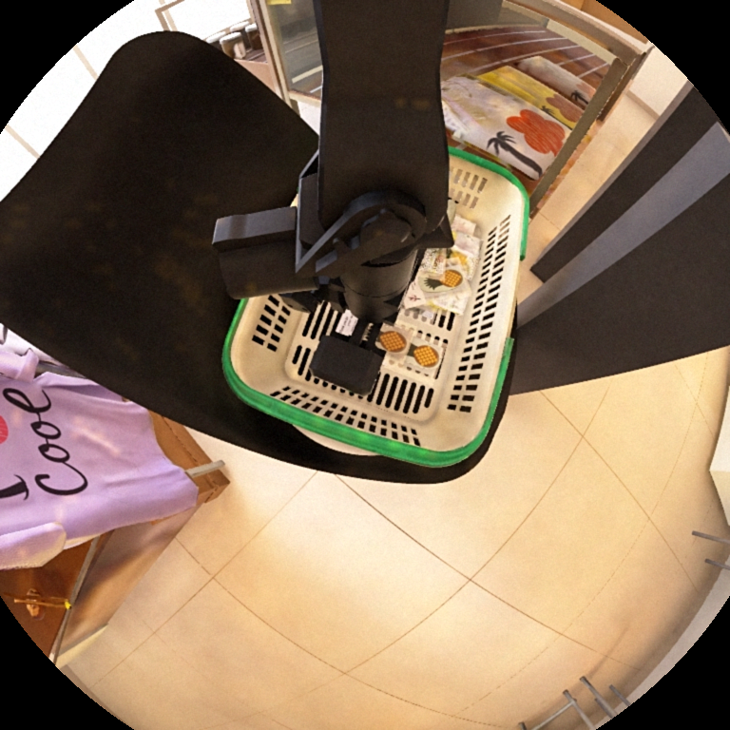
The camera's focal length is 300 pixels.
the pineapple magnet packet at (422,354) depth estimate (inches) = 16.1
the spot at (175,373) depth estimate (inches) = 10.3
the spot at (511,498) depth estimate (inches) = 30.2
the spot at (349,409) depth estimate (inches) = 14.7
